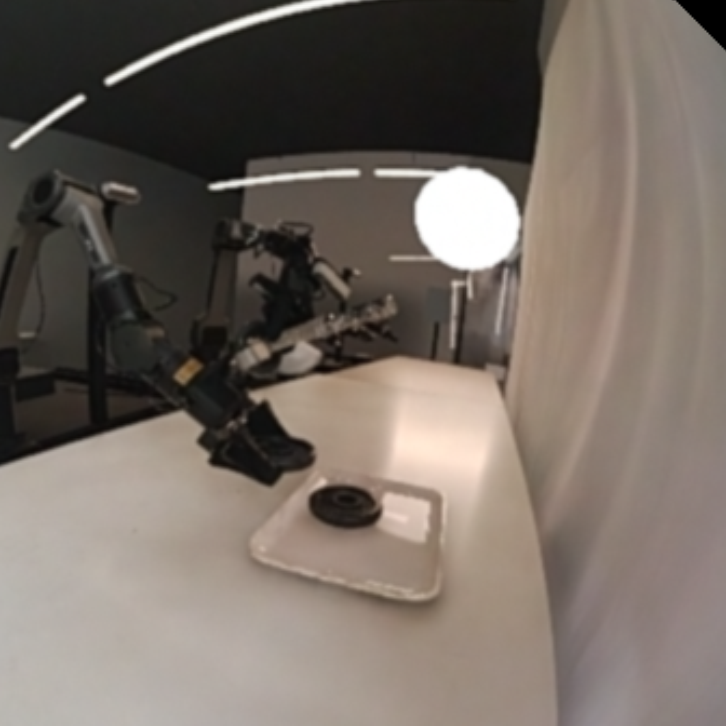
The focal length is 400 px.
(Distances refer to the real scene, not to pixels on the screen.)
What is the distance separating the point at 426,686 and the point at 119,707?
21.2cm

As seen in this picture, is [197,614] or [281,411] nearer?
[197,614]

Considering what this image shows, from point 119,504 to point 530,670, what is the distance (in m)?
0.471

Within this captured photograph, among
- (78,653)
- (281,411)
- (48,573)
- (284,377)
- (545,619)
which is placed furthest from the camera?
(284,377)

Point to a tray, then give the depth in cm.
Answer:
(390,558), 37.4 cm

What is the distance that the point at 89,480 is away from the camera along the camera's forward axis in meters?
0.430

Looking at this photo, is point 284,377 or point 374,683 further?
point 284,377

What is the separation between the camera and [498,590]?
339mm

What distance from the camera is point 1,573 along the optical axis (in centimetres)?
21.1

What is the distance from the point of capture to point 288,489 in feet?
1.688

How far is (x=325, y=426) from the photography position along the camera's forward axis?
0.850 metres

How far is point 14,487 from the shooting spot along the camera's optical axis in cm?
36.0

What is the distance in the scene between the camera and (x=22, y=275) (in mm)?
418

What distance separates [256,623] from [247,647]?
2.8cm

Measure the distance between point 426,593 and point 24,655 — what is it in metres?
0.338

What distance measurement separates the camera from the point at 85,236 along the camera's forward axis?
39.8cm

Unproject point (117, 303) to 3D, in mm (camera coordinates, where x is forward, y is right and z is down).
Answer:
(401, -281, -81)

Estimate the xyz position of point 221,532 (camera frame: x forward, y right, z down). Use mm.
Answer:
(378, -150, 181)
